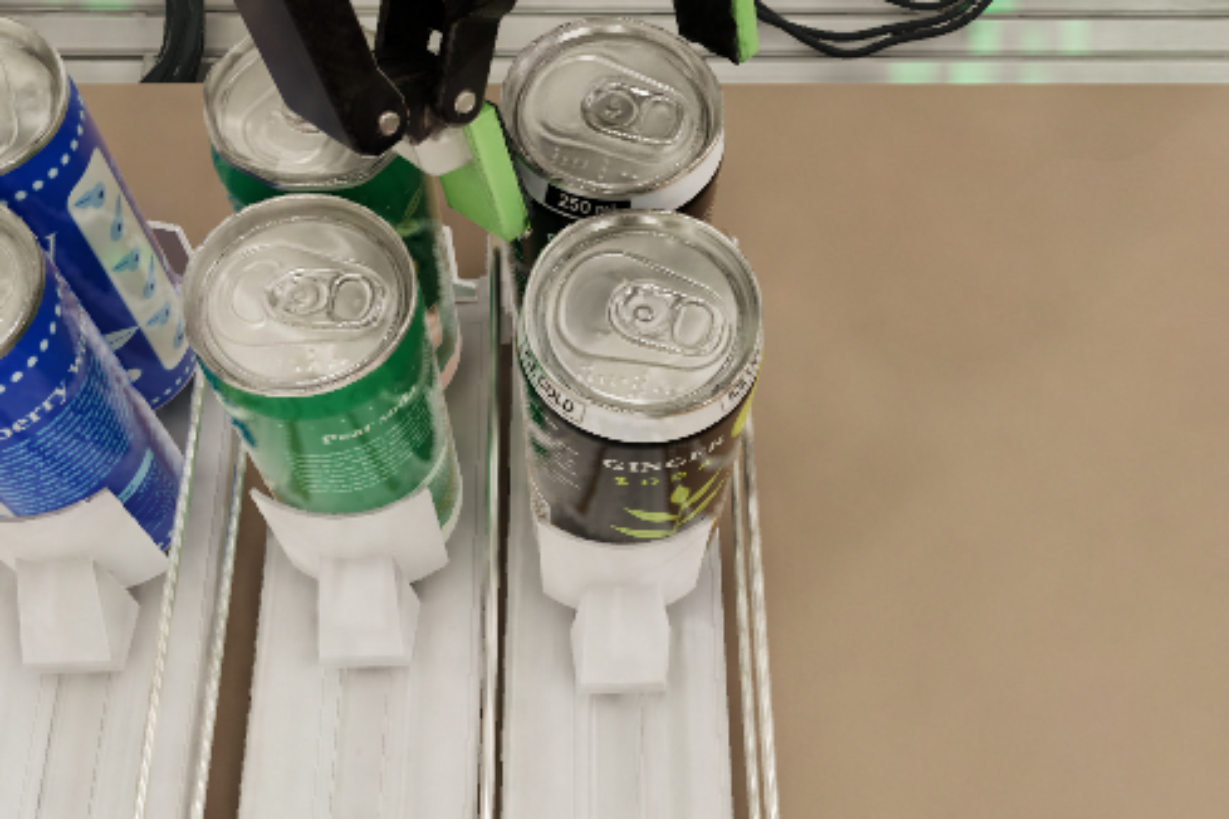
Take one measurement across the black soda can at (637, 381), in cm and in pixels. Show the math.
True size ≈ 5.3 cm
Opposite edges: (518, 370), (753, 392)
Size in pixels = √((753 - 518)² + (392 - 370)²) = 236 px
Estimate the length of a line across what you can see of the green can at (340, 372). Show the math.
True size ≈ 5.0 cm
Opposite edges: (217, 399), (434, 353)
Size in pixels = √((434 - 217)² + (399 - 353)²) = 222 px
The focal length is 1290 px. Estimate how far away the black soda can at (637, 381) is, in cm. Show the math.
Depth = focal length · true size / size in pixels = 1290 · 5.3 / 236 = 29.0 cm
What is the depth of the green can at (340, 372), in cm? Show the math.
Depth = focal length · true size / size in pixels = 1290 · 5.0 / 222 = 29.1 cm
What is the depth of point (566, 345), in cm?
28.5
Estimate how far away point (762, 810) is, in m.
0.381
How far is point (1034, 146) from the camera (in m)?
0.501
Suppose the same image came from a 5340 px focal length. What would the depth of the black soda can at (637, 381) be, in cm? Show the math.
Depth = focal length · true size / size in pixels = 5340 · 5.3 / 236 = 119.9 cm
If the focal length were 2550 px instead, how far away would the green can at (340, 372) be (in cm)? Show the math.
Depth = focal length · true size / size in pixels = 2550 · 5.0 / 222 = 57.4 cm
